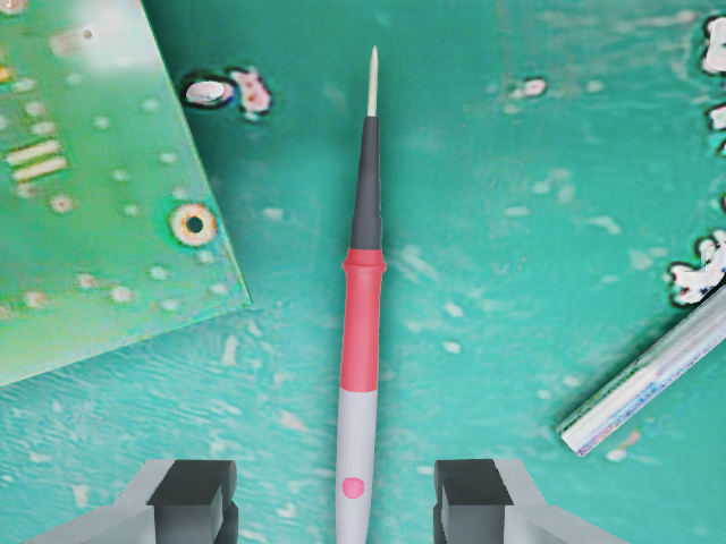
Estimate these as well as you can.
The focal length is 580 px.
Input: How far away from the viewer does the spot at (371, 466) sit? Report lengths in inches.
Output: 5.8 inches.
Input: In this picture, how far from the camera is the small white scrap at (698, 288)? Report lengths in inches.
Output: 5.7 inches.
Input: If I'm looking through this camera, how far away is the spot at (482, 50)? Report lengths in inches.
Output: 5.5 inches.
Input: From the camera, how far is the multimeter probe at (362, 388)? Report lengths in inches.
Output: 5.6 inches.
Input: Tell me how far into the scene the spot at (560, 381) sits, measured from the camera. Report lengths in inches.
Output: 6.0 inches.
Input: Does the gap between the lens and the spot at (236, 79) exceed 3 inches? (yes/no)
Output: Yes.
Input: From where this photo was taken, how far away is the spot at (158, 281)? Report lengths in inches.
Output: 4.3 inches.
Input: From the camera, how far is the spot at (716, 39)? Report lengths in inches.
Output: 5.4 inches.
